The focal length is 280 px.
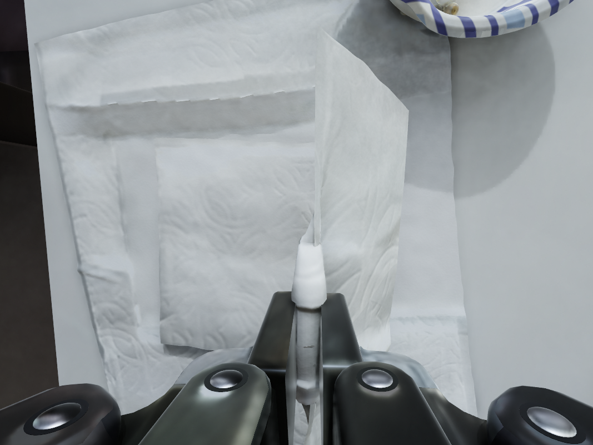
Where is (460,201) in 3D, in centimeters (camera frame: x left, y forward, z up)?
(-11.7, 19.4, 1.5)

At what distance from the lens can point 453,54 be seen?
18.6 centimetres

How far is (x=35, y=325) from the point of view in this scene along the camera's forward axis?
111.7 centimetres

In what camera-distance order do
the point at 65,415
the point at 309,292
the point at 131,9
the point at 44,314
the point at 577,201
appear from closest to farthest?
the point at 65,415, the point at 309,292, the point at 577,201, the point at 131,9, the point at 44,314

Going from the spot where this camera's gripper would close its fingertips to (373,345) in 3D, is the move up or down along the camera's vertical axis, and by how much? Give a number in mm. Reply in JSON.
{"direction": "down", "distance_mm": 23}

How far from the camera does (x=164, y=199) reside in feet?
0.72

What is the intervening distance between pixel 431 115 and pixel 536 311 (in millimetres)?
159

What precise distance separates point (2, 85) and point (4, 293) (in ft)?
3.36

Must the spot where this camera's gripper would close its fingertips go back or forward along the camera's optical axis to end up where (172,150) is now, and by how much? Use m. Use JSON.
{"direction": "forward", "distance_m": 0.131}

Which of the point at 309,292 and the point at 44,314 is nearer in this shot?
the point at 309,292

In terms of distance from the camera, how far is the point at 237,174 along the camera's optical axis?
0.688ft

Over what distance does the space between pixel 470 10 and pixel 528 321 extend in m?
0.22

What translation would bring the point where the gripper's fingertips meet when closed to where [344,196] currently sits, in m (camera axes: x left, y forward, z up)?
(-0.013, 0.010, 0.039)

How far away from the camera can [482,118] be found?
0.615 ft

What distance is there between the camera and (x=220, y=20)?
0.660 feet

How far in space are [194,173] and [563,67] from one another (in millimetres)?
264

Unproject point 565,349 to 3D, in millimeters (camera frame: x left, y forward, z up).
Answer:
(-196, 194, -92)

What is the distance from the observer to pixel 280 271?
0.21 meters

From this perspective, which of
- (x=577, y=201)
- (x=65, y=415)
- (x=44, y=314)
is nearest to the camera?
(x=65, y=415)

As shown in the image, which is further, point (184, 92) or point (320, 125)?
point (184, 92)

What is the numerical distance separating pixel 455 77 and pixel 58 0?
0.957ft

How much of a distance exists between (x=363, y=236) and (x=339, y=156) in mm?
33

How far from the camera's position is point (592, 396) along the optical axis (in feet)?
0.64

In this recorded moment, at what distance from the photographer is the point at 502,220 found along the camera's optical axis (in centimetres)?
19.2

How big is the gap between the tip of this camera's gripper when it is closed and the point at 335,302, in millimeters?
17

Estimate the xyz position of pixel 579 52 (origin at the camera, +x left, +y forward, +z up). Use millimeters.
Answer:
(-188, 176, 112)
